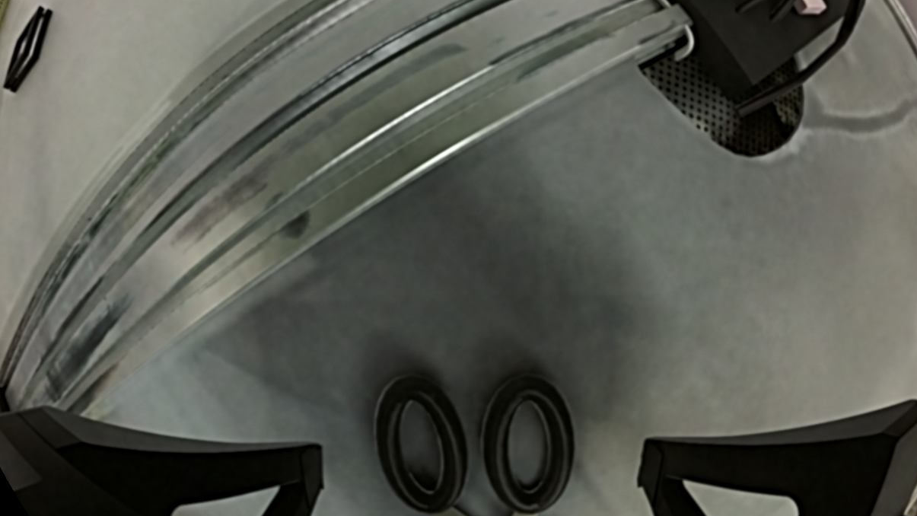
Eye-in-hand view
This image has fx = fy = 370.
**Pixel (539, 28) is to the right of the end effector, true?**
yep

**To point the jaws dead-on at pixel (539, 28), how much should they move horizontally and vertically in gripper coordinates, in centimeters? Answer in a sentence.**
Aligning the claw with pixel (539, 28) in the end effector's frame takes 2.1 centimeters to the right and 14.0 centimeters up.

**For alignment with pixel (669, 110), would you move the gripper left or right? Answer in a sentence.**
To reach pixel (669, 110), the hand has to go right.

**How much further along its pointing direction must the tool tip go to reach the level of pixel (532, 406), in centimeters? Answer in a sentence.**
The axial distance from the jaws to pixel (532, 406) is 2.5 centimeters.

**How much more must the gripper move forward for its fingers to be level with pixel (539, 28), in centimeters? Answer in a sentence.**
Measured along the approach axis, the fingertips are short of pixel (539, 28) by 1.6 centimeters.

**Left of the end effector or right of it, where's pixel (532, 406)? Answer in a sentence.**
Aligning the TCP with pixel (532, 406) requires a shift to the right.

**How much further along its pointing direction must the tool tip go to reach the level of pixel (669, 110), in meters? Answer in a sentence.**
To be level with pixel (669, 110), the gripper must still advance 0.020 meters.

